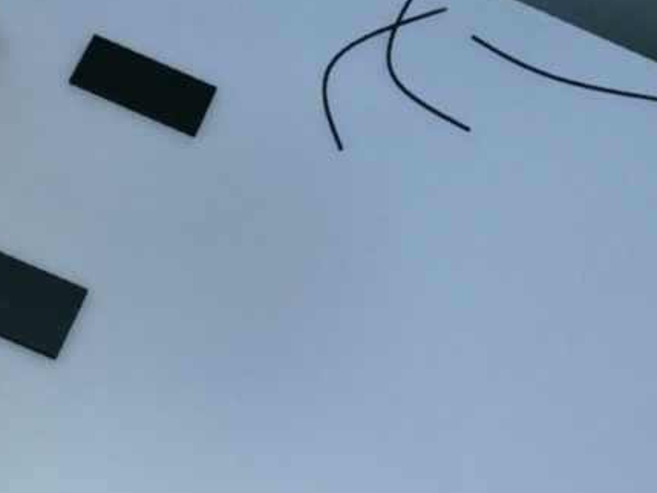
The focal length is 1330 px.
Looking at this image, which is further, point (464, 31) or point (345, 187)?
point (464, 31)

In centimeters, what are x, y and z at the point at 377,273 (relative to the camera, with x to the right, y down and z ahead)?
(6.5, 3.6, 180.5)

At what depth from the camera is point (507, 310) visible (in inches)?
72.49

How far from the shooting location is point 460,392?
1.750 metres

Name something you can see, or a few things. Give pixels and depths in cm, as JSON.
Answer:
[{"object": "black rectangular slab", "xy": [135, 91], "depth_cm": 182.5}]

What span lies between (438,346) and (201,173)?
393 millimetres

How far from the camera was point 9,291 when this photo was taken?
5.278 feet

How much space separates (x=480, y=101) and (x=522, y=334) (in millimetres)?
390

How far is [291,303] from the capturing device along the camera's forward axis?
1.738 metres

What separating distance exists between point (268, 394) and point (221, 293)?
0.149 meters

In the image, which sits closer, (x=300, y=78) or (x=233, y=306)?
(x=233, y=306)

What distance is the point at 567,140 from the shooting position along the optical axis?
2037 millimetres

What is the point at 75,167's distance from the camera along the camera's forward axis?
174.1cm

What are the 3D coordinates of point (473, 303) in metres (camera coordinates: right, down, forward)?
(0.197, 0.078, 1.829)

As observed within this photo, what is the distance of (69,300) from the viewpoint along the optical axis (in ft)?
5.342

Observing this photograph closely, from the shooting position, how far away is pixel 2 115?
1746 mm

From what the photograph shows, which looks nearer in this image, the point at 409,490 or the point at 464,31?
the point at 409,490

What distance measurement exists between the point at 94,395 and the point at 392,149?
59.6 cm
